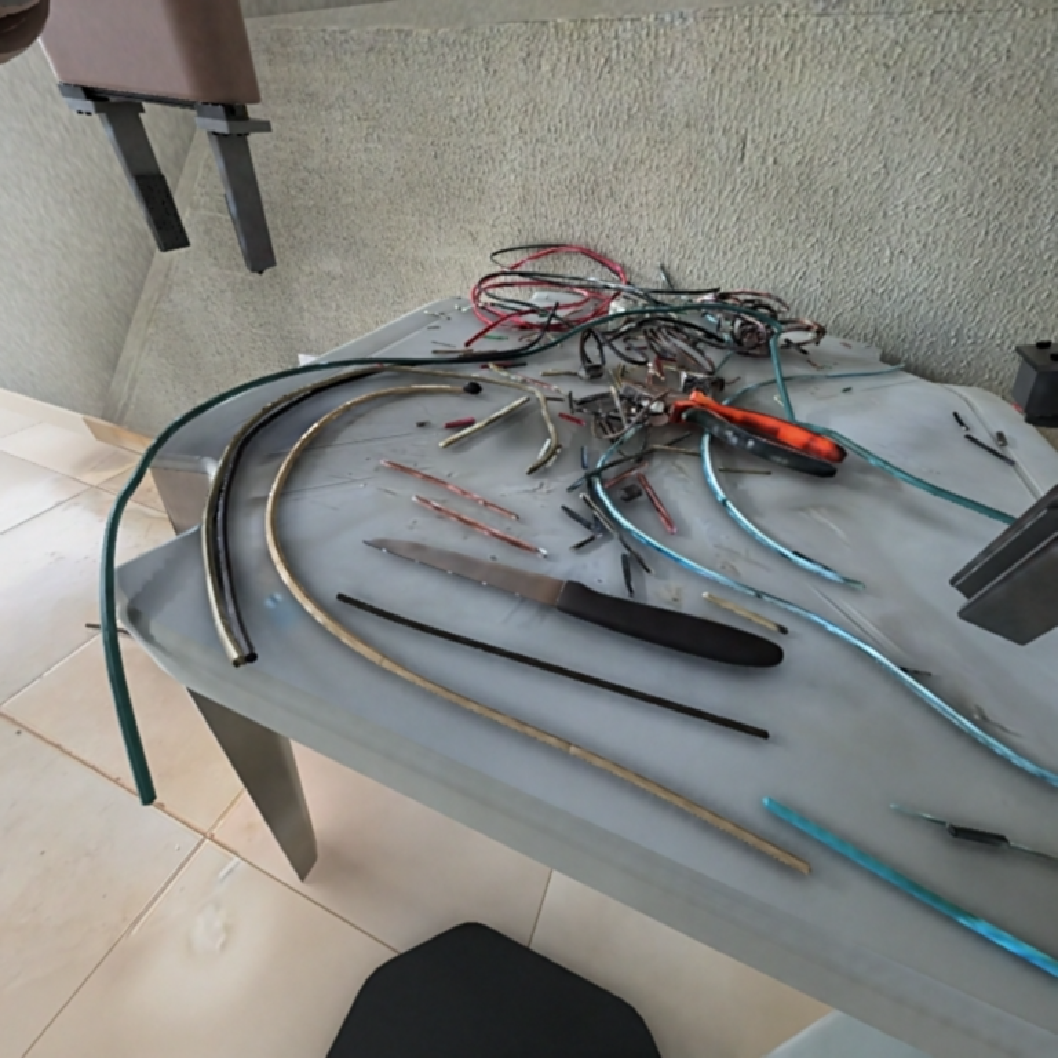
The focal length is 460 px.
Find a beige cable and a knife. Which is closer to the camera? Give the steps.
Beige cable: pixel (759, 845), depth ≈ 16.3 cm
Knife: pixel (682, 628), depth ≈ 22.0 cm
Comparison: 16.3 < 22.0
Answer: beige cable
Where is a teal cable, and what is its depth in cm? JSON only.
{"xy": [145, 788], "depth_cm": 20.8}
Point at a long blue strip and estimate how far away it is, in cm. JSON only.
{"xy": [920, 690], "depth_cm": 21.2}
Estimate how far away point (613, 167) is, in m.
0.60
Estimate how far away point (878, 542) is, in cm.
29.9
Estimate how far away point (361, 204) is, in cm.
75.1
